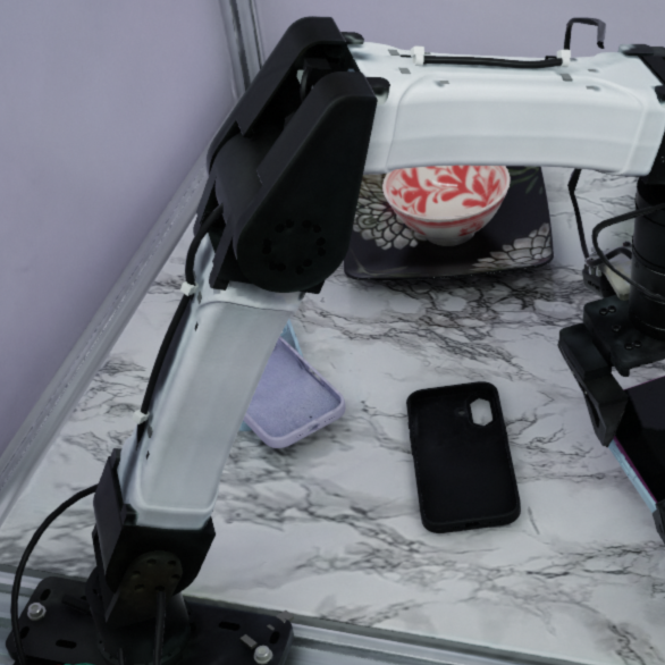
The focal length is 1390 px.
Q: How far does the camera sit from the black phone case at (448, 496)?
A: About 107.4 cm
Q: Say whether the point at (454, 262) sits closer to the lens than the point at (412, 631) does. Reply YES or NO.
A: NO
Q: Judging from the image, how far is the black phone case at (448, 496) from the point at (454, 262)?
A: About 28.7 cm
